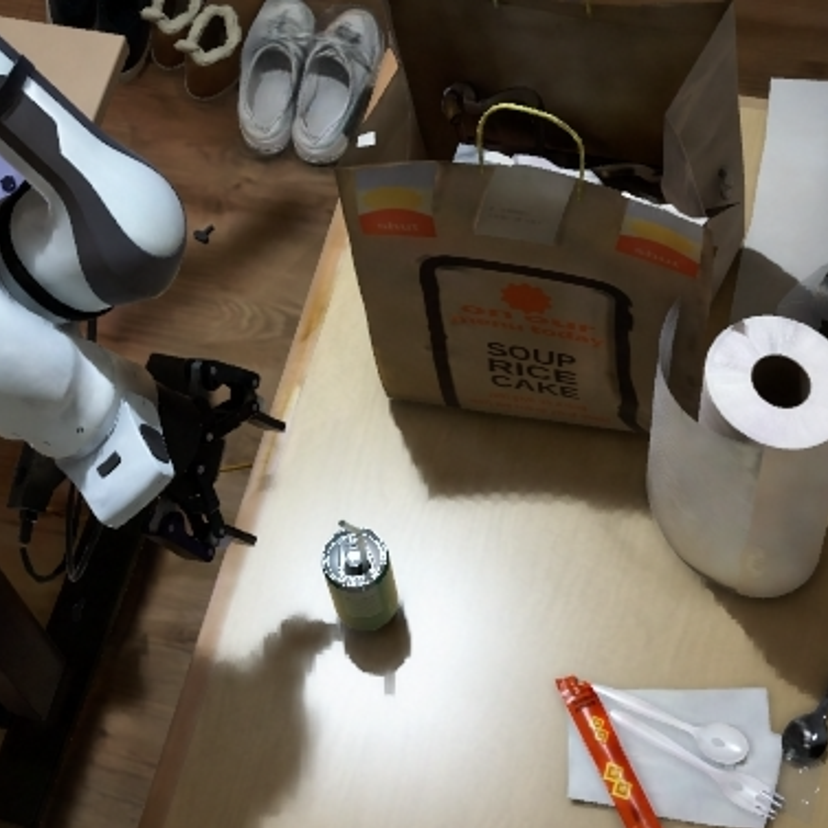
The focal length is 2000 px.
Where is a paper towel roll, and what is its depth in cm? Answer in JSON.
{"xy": [747, 539], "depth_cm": 160.1}
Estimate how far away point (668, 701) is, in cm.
167.2
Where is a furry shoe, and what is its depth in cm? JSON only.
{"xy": [207, 40], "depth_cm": 294.9}
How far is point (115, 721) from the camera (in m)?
2.564
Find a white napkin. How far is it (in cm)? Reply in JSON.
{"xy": [681, 780], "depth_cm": 164.2}
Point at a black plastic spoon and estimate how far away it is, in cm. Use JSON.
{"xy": [804, 741], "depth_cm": 163.9}
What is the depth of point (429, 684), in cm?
171.6
